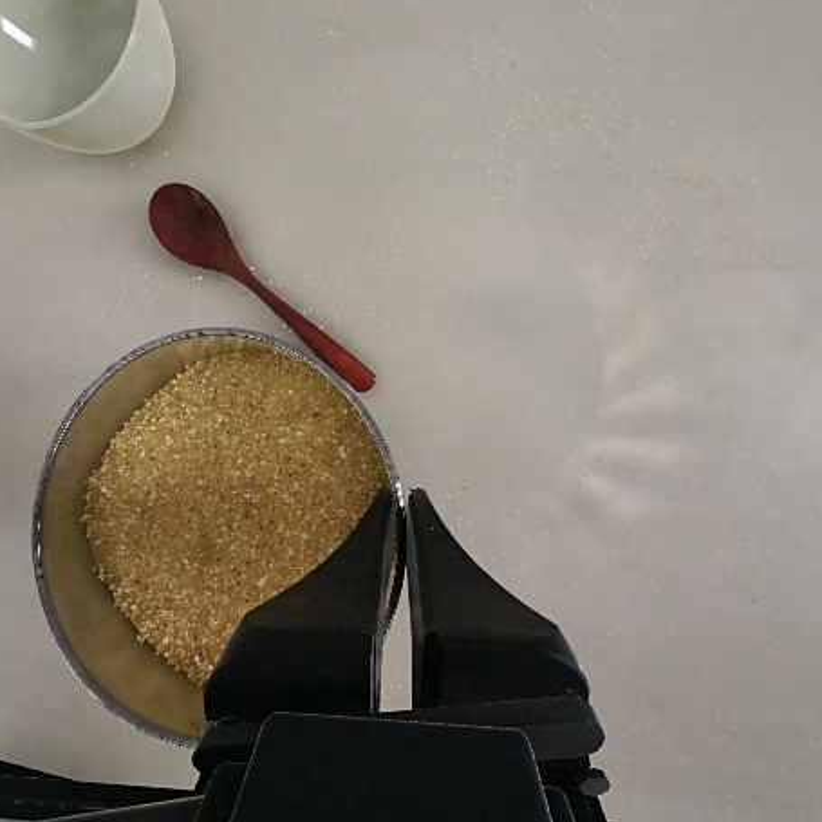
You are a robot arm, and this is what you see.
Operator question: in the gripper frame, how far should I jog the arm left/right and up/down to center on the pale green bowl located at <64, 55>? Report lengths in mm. Left: 227 mm, up: 227 mm.
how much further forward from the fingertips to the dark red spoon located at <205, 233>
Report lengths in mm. 129 mm.
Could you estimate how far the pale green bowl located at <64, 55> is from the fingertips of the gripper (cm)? 35.9 cm.
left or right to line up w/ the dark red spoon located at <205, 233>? Left.
